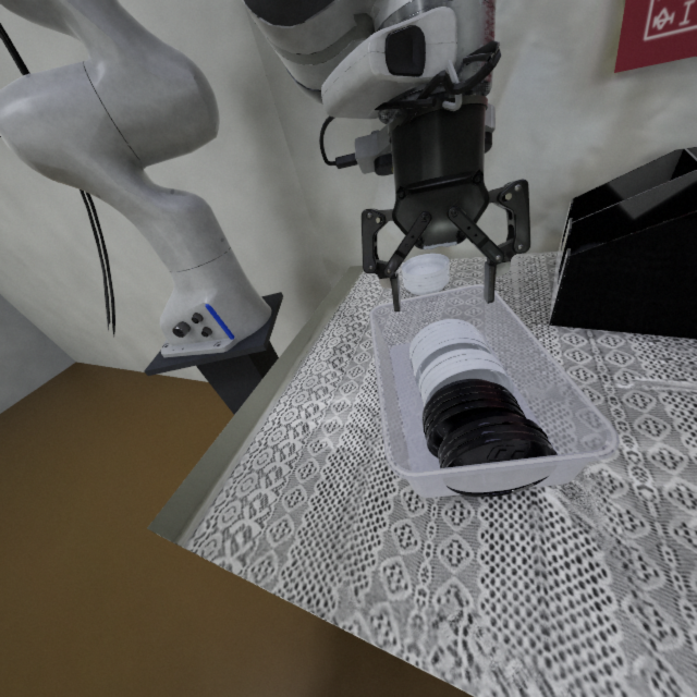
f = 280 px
How far away does the surface at 469,344 sit from the point where this was shot? (in m) Just the number.
0.296
The surface at 88,46 and the surface at 323,25: which one is nearer to the camera?
surface at 323,25
what's the real distance the surface at 443,144 to the surface at 469,344
(in m) Just the number.
0.180
I'm trying to tell which is farther from the camera, the surface at 669,257 or the surface at 443,144.
surface at 669,257
Looking at this photo, what's the depth of the surface at 380,225? (in m) Just the number.
0.268
